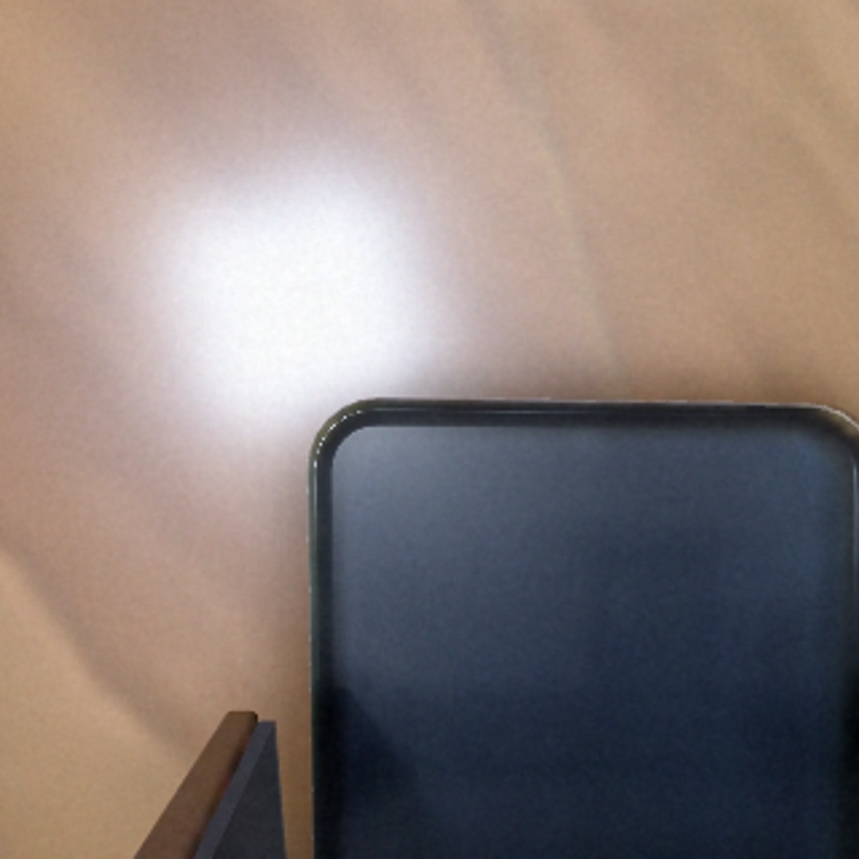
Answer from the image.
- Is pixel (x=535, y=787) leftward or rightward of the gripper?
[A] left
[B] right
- A
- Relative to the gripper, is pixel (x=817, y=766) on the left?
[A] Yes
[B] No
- B
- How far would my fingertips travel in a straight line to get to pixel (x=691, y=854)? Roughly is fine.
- 1 inch
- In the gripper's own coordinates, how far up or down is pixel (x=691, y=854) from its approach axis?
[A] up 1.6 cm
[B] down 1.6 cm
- B
